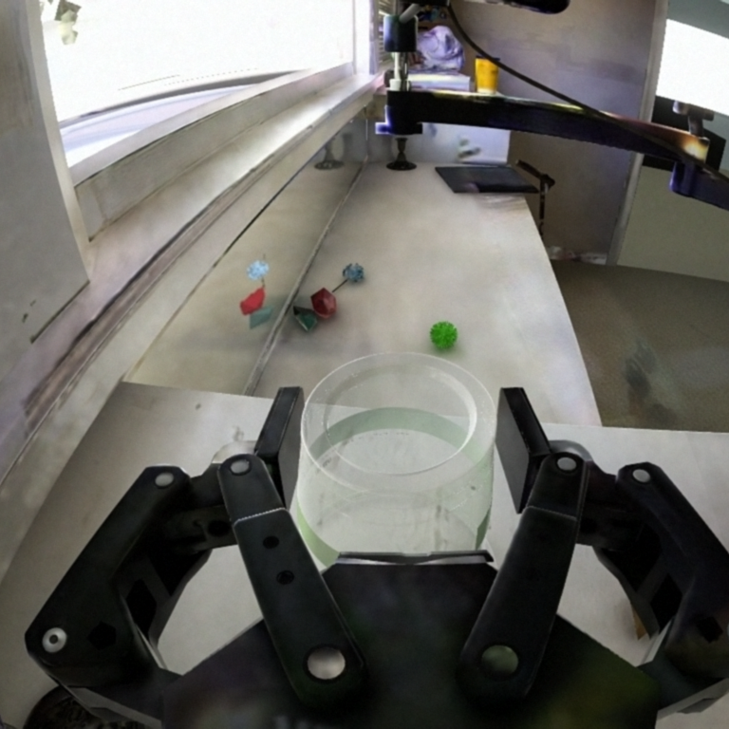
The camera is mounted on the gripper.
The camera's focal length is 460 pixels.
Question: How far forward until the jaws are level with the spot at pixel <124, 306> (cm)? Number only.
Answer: 10.2

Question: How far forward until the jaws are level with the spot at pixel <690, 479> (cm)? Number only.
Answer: 4.2

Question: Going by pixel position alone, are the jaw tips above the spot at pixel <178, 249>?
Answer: No.

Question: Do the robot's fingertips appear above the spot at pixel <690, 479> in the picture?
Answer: Yes.

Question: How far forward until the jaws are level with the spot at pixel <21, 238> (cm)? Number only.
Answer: 6.4

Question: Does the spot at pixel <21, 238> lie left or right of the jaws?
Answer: left

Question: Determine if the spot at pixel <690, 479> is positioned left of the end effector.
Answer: No.

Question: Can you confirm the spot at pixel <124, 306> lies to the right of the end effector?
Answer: No.

